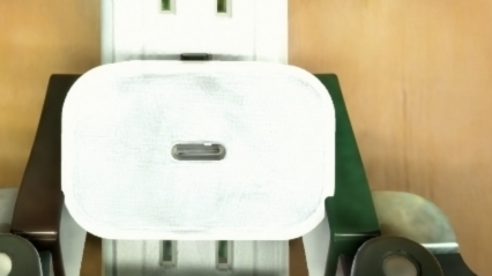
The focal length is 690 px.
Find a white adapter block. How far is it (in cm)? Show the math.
Location: (156, 153)
Edge pixels: (61, 150), (334, 150)
Span in the image = 334 - 61 = 273 px
Physical span ≈ 4.2 cm
Distance from the camera = focal length · physical span / span in the image = 690 · 4.2 / 273 = 10.6 cm
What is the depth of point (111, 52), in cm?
15.4
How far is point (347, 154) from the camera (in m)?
0.112
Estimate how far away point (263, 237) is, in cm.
10.5
